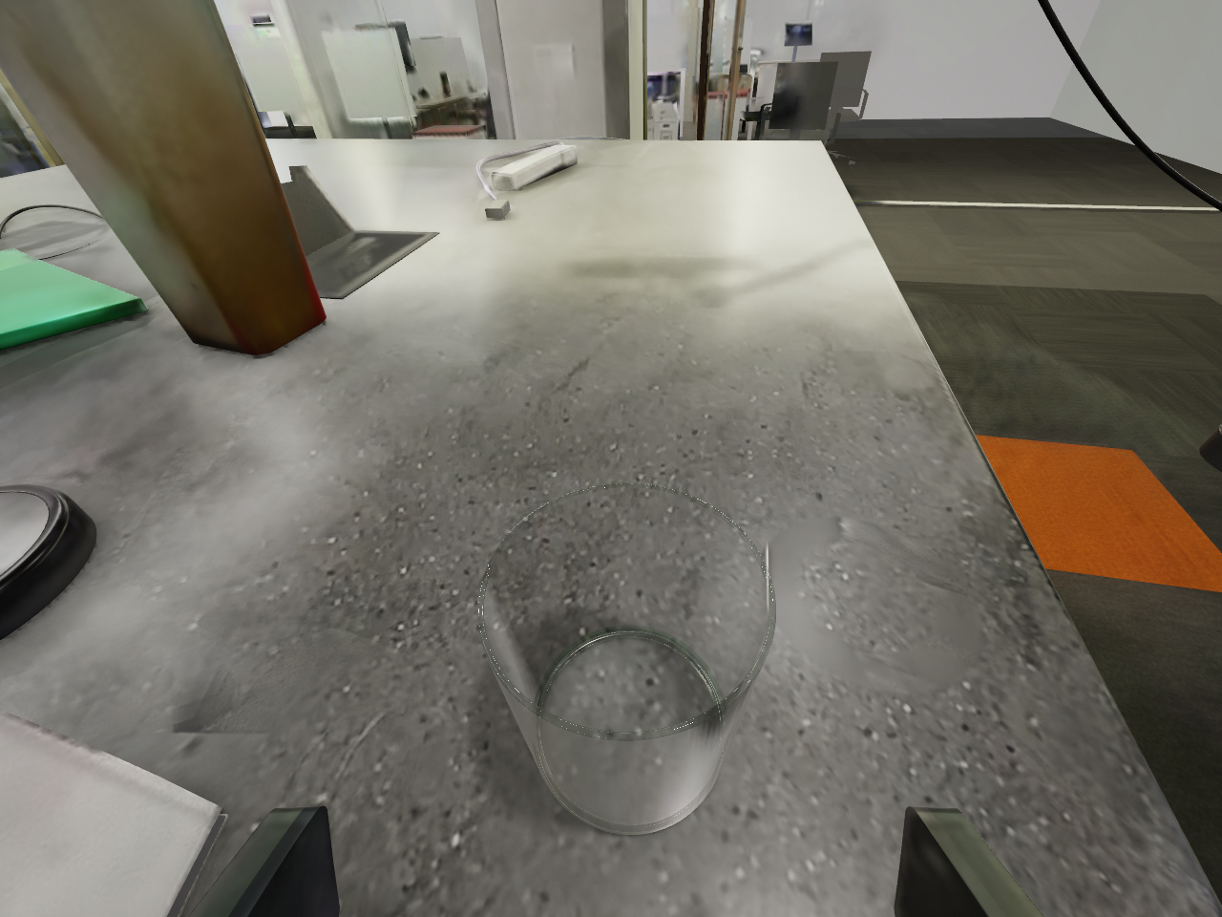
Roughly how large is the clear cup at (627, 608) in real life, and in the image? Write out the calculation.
Real size: about 10.4 cm
Edges: (556, 799), (672, 489)
Size in pixels = sqrt((672 - 556)^2 + (799 - 489)^2) = 331 px
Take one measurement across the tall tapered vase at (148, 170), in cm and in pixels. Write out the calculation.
Real size: about 13.2 cm
Edges: (86, 194), (261, 129)
Size in pixels = sqrt((261 - 86)^2 + (194 - 129)^2) = 187 px
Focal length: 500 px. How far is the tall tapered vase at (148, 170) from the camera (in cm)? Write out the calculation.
Depth = focal length * real size / size in pixels = 500 * 13.2 / 187 = 35.3 cm
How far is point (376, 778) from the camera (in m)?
0.185
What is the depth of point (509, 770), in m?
0.185
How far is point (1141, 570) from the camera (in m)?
1.378
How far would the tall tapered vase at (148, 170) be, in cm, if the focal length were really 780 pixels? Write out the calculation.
Depth = focal length * real size / size in pixels = 780 * 13.2 / 187 = 55.1 cm
